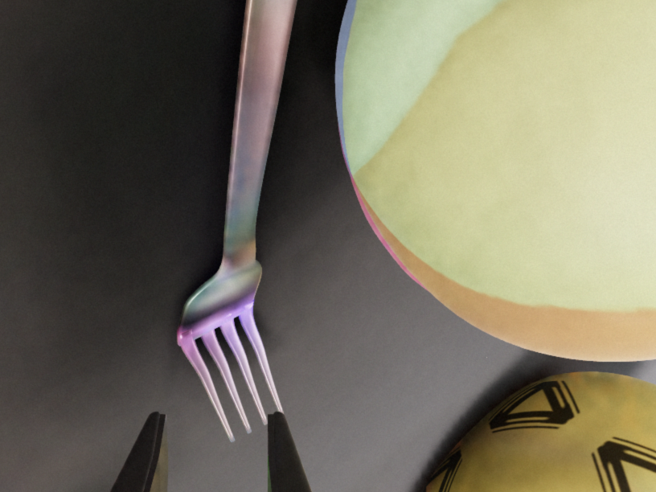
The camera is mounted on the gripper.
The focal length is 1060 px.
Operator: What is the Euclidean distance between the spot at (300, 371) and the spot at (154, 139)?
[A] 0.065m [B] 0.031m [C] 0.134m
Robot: C
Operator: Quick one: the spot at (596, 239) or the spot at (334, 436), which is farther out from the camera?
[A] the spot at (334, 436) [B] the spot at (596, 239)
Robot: A
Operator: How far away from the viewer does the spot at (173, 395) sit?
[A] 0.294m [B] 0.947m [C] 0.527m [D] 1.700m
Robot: A
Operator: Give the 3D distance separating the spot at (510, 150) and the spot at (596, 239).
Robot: 0.020m
